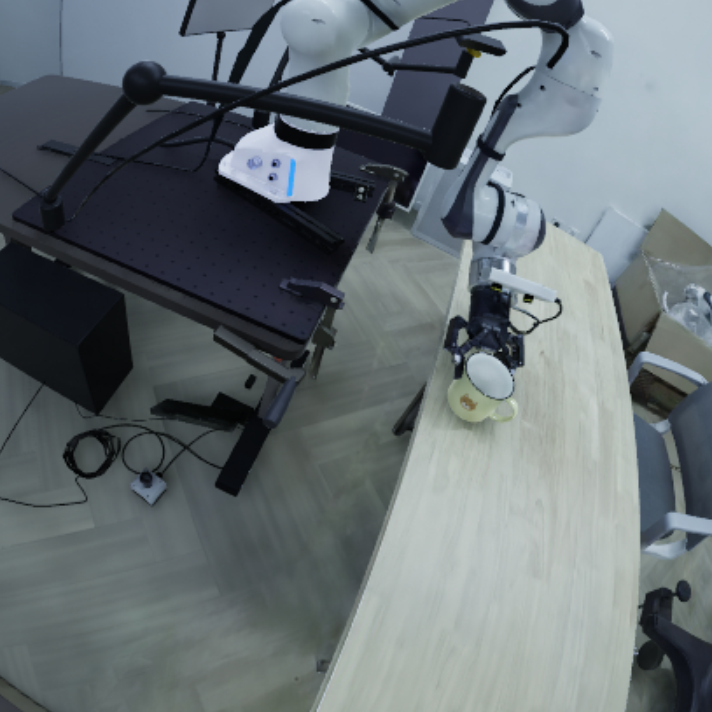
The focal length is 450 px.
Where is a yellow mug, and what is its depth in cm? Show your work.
Position in the image: (466, 394)
Opposite edges: (482, 352), (482, 419)
Apparent size = 419 - 352 = 67 px
Physical size ≈ 11.4 cm
Distance = focal length · physical size / apparent size = 450 · 11.4 / 67 = 76.6 cm
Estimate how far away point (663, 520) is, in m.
0.806
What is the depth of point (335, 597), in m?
1.144
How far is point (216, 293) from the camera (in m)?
0.667
